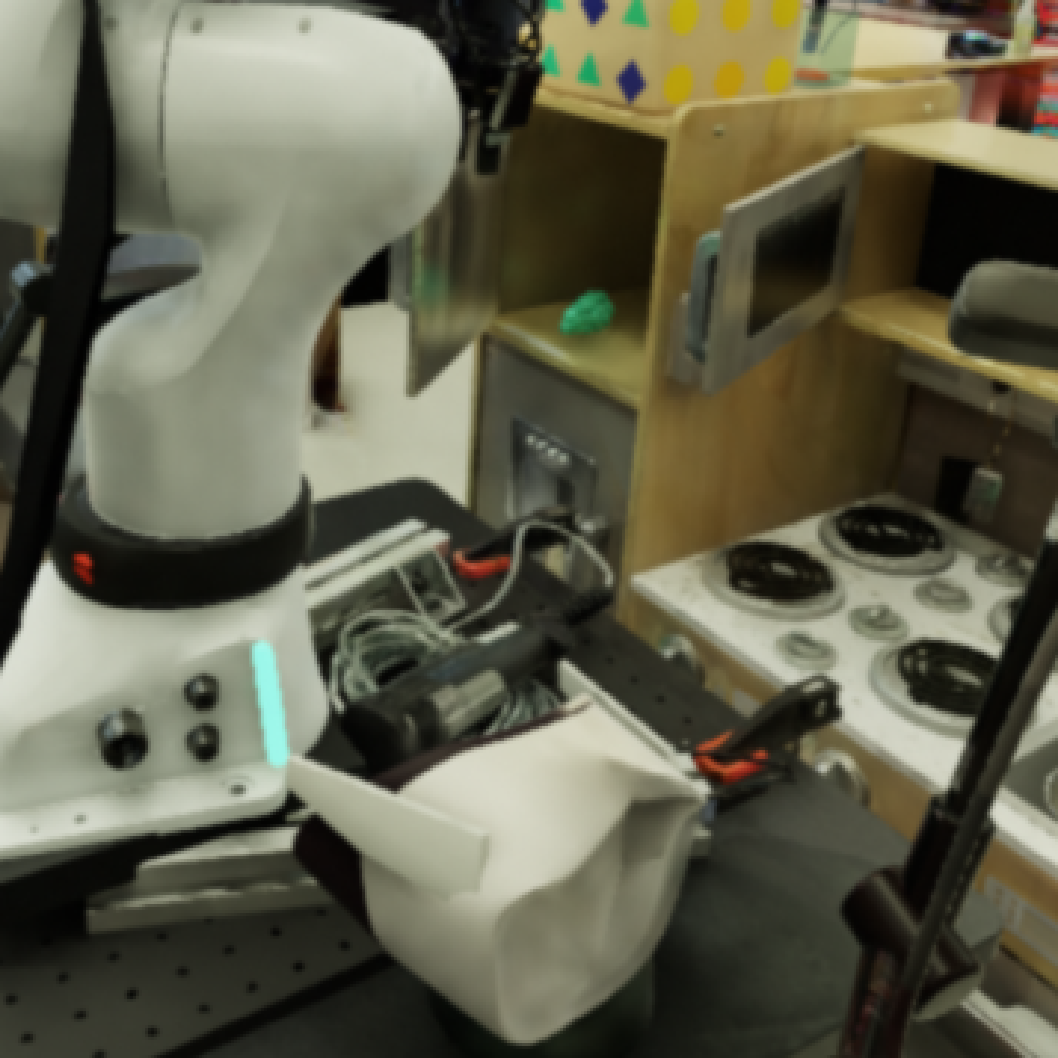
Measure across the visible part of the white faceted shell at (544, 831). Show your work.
Real span ≈ 15.9 cm
Edge pixels: (395, 960), (657, 735)
Span in pixels = √((657 - 395)² + (960 - 735)²) = 345 px
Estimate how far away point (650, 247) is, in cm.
154.7
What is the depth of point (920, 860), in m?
0.51
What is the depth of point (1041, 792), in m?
1.08
